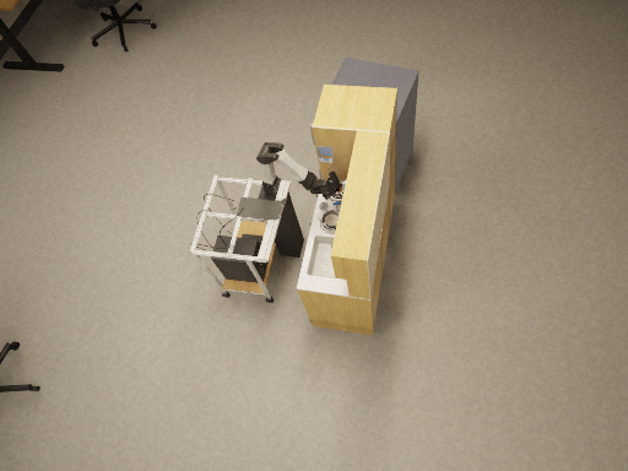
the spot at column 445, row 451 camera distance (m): 2.56
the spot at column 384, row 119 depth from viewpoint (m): 2.33
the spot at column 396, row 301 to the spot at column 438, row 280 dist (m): 0.30
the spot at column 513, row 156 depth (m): 3.39
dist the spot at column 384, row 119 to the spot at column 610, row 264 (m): 1.75
